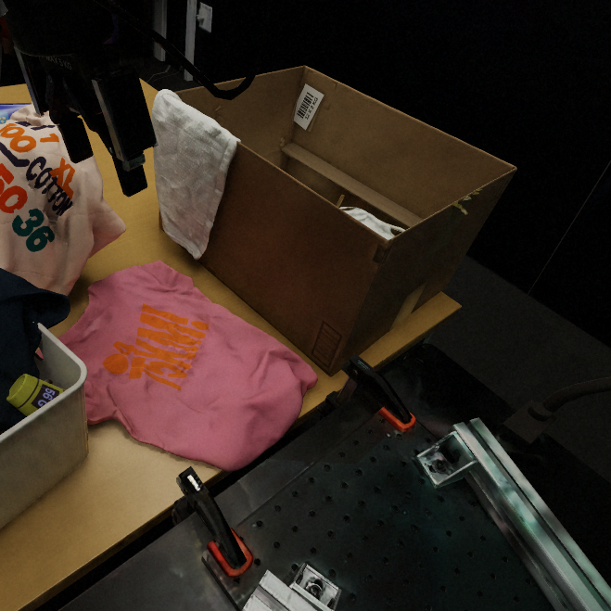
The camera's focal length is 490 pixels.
camera depth of pixel (170, 129) (centimeters): 75.9
estimated depth of pixel (462, 142) (centimeters): 85.7
depth of pixel (116, 155) (centimeters): 35.8
farther from viewpoint pixel (225, 485) vs pixel (330, 280): pixel (225, 485)
pixel (47, 561) to pixel (462, 142) dist (centimeters): 84.8
depth of pixel (419, 272) (centimeters): 78.5
pixel (170, 129) → pixel (116, 155) length (centimeters): 44.1
